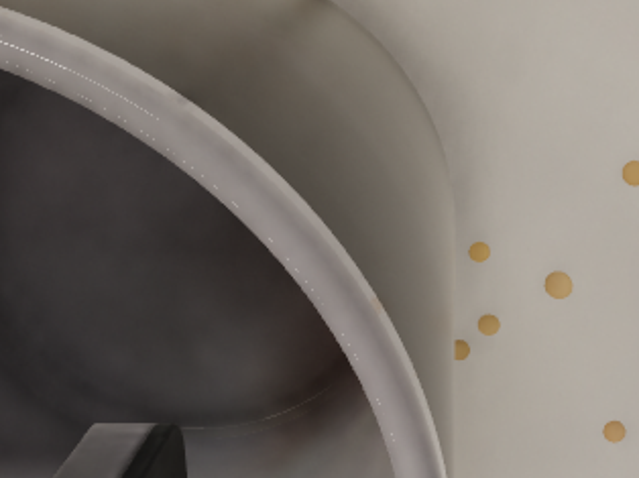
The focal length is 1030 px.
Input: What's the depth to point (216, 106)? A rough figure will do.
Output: 7 cm
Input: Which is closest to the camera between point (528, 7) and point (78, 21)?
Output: Point (78, 21)
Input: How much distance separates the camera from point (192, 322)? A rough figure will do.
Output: 18 cm
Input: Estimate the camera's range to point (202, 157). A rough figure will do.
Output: 7 cm
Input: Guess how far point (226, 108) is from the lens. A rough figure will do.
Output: 8 cm
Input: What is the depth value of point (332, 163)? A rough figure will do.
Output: 9 cm
